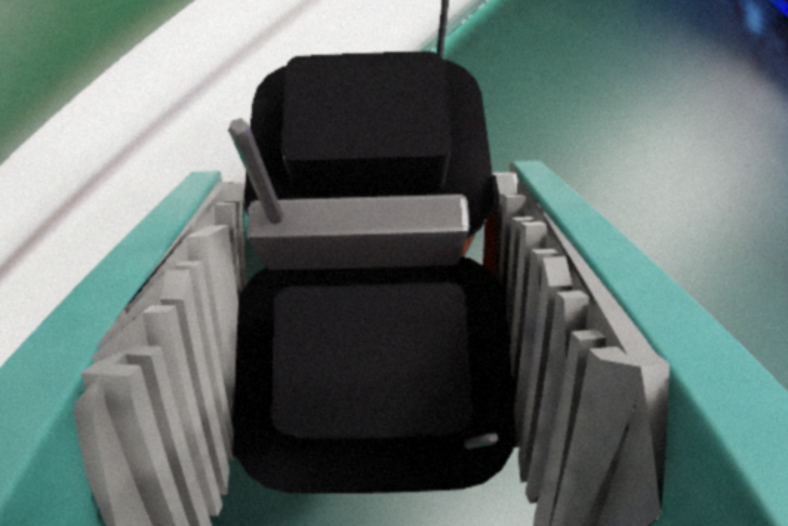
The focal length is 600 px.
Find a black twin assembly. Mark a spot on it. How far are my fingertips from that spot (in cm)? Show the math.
Where the fingertips would meet: at (368, 256), depth: about 7.8 cm
Black twin assembly: at (391, 319), depth: about 5.5 cm
Ahead = object depth - fingertip depth = 5.5 - 7.8 = -2.3 cm
Right of the fingertips: about 0.2 cm
Down from the fingertips: about 0.4 cm
Straight-line distance = sqrt(ahead^2 + right^2 + down^2) = sqrt((-2.3)^2 + 0.2^2 + 0.4^2) = 2.3 cm
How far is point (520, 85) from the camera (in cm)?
14.4
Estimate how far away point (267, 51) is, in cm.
13.8
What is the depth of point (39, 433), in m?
0.029
